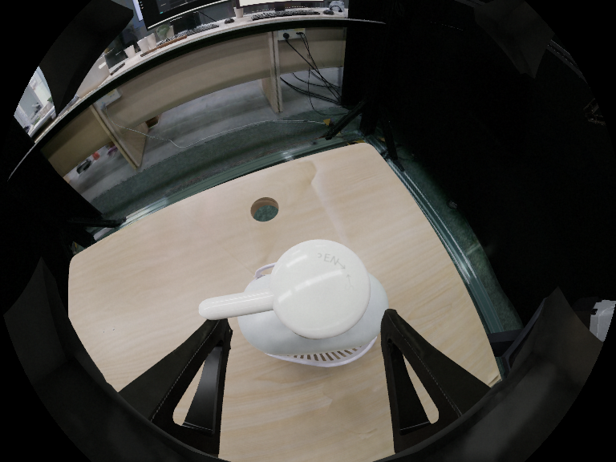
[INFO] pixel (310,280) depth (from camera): 6 centimetres
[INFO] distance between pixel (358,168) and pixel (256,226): 22 centimetres
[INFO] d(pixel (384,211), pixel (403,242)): 6 centimetres
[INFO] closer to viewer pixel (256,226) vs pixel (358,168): Pixel (256,226)
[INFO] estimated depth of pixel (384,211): 36 centimetres
